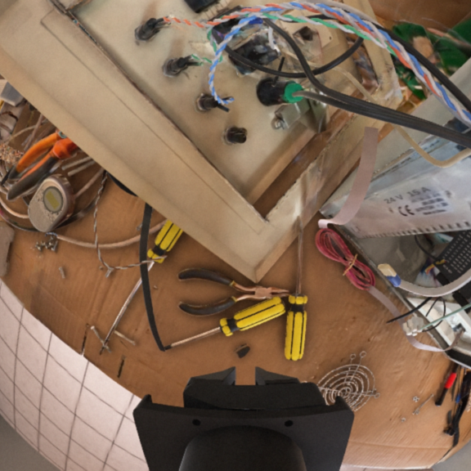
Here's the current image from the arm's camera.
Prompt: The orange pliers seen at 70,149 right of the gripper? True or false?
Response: False.

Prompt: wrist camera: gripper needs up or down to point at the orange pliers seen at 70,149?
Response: up

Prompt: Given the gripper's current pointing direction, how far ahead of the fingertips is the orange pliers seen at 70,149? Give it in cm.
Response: 2.2

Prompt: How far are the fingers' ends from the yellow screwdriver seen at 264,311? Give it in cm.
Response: 7.0

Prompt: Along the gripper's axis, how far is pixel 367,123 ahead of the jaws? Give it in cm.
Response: 6.4

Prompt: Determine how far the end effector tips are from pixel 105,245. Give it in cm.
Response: 20.4

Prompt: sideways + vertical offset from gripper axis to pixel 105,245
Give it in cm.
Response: 16.3 to the left and 10.8 up

